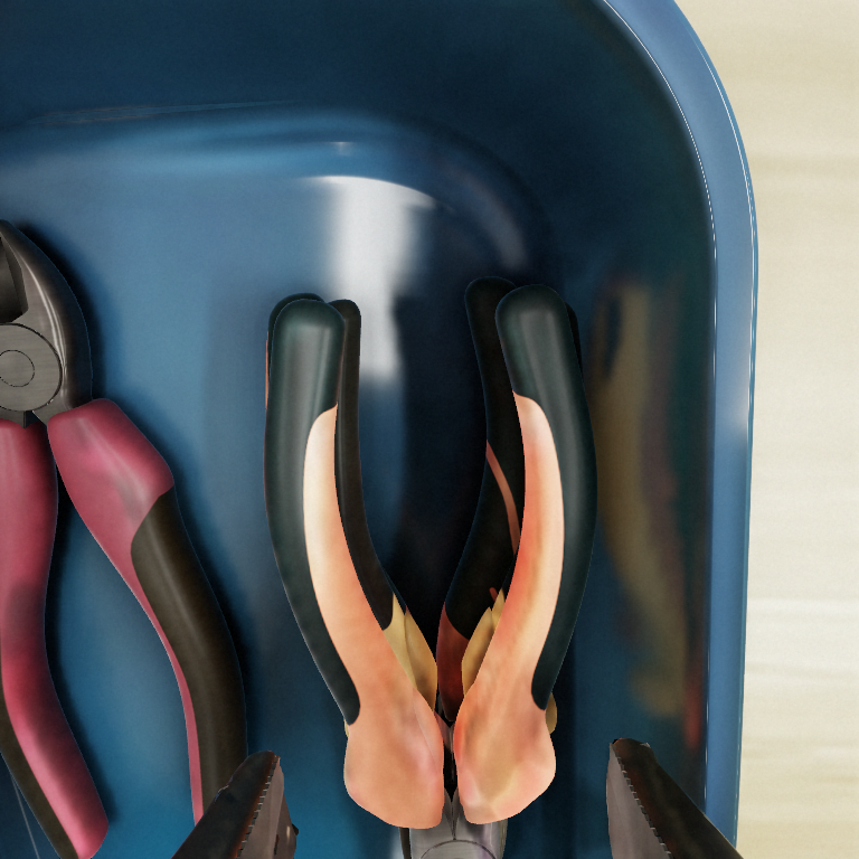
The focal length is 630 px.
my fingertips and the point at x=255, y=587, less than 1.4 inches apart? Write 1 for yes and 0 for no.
0

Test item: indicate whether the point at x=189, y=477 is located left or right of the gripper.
Left, as far as I can tell.

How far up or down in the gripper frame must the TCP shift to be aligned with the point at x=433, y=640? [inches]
It's 1.0 inches down.

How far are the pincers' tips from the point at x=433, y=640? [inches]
2.4 inches in a straight line.

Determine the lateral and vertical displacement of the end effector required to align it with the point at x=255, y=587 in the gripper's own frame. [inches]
Shift 1.7 inches left and 0.4 inches down.

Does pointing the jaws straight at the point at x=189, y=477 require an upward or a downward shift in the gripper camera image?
Move up in the image.

